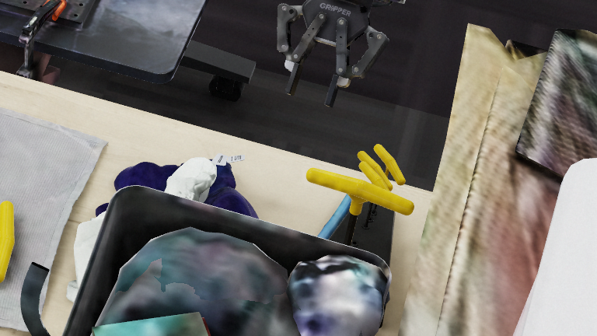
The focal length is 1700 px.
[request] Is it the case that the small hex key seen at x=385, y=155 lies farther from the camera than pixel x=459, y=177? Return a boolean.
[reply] True
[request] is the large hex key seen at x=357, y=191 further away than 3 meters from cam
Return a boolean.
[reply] False
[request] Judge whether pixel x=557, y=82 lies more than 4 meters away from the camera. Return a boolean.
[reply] False
